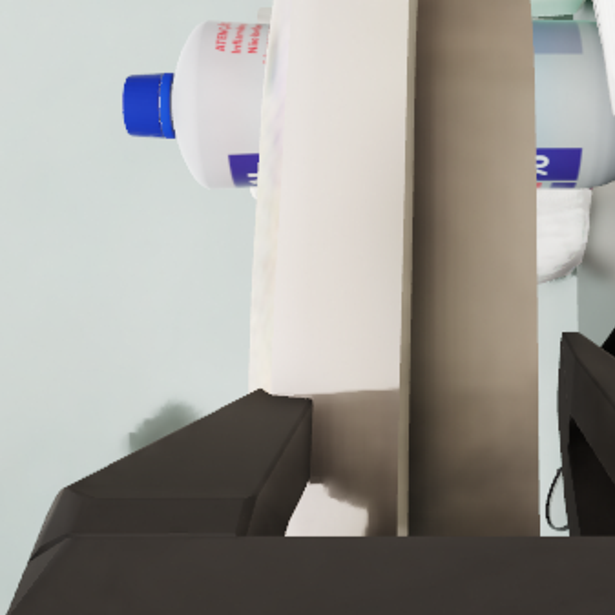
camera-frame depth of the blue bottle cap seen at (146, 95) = 57.8 centimeters
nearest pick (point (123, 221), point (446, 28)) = point (446, 28)
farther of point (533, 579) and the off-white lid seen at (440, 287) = the off-white lid seen at (440, 287)
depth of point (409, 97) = 14.9 centimeters
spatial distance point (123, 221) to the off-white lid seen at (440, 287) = 63.3 centimeters
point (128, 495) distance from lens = 11.1 centimeters
